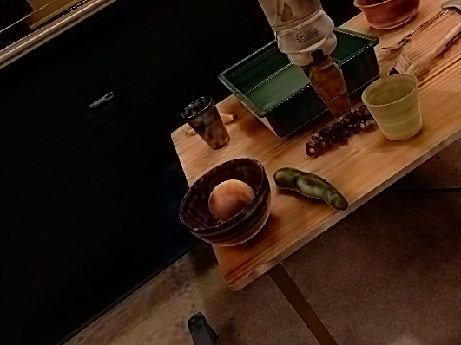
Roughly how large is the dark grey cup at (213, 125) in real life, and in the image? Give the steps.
True size ~ 11.6 cm
Edges: (192, 102), (228, 142)
Size in the image = sqrt((228 - 192)**2 + (142 - 102)**2) = 54 px
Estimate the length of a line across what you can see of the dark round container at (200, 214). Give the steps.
True size ~ 13.4 cm
Edges: (196, 236), (264, 169)
Size in the image = sqrt((264 - 196)**2 + (236 - 169)**2) = 95 px
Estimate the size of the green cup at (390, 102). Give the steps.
True size ~ 10.3 cm
Edges: (388, 75), (394, 140)
Size in the image = sqrt((394 - 388)**2 + (140 - 75)**2) = 65 px
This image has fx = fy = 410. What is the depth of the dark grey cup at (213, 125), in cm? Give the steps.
Depth = focal length * true size / size in the image = 410 * 11.6 / 54 = 88.1 cm
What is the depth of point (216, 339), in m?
1.035
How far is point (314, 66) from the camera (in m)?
0.600
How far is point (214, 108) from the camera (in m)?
0.834
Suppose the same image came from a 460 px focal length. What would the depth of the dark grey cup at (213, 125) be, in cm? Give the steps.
Depth = focal length * true size / size in the image = 460 * 11.6 / 54 = 98.8 cm
